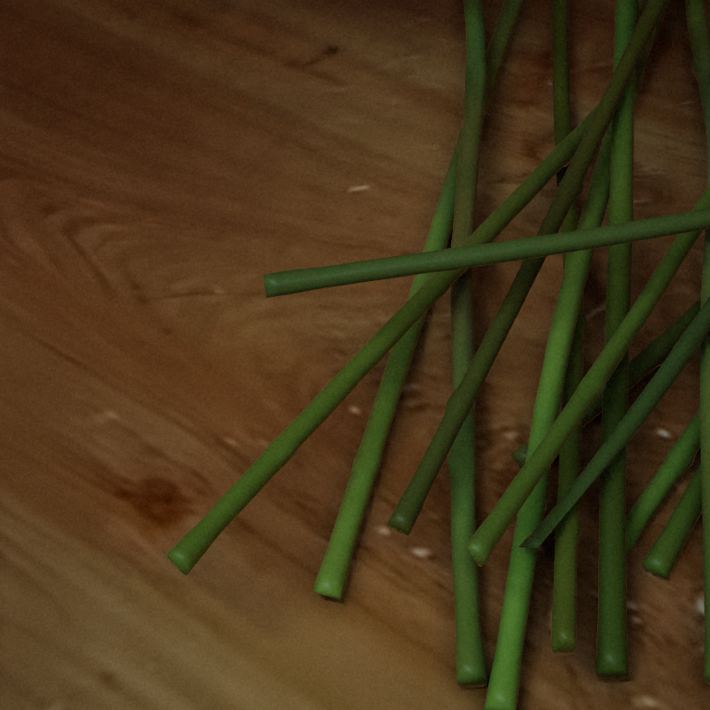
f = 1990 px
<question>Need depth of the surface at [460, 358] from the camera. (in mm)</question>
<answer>It's about 426 mm away.</answer>
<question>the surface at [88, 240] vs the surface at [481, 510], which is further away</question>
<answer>The surface at [88, 240] is more distant.</answer>
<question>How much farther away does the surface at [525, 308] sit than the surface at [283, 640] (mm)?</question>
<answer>Looks like 62 mm.</answer>
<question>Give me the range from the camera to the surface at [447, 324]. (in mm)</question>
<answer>The surface at [447, 324] sits about 451 mm away.</answer>
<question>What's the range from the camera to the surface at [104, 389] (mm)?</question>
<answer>447 mm or so.</answer>
